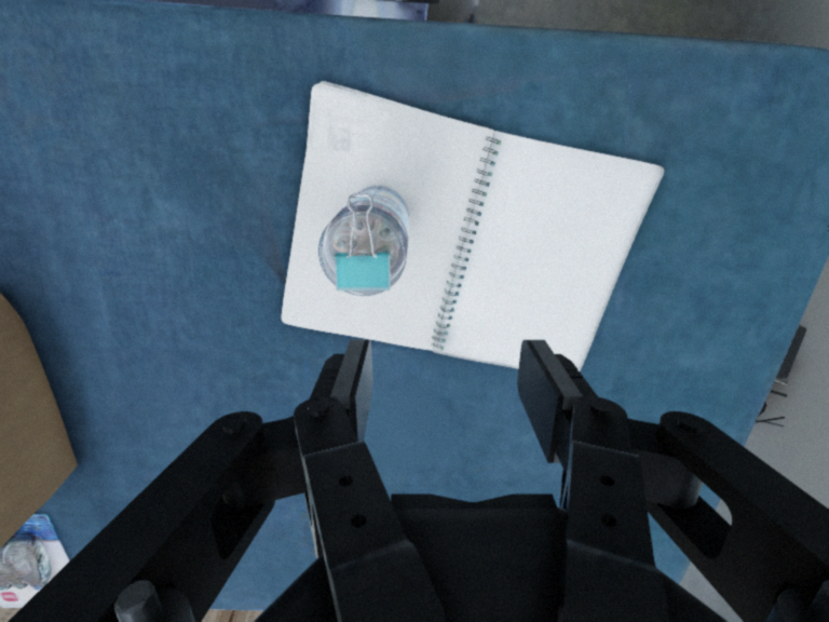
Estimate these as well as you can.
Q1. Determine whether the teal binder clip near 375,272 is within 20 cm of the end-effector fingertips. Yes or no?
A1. Yes.

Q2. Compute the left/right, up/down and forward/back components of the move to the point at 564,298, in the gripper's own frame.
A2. 13.1 cm right; 6.8 cm down; 24.8 cm forward.

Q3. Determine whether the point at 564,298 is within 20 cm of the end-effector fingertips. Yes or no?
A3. No.

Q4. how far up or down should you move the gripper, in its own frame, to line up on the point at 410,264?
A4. 3.2 cm down.

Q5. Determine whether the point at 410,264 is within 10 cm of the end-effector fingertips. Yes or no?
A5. No.

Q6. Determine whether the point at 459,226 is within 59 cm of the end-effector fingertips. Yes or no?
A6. Yes.

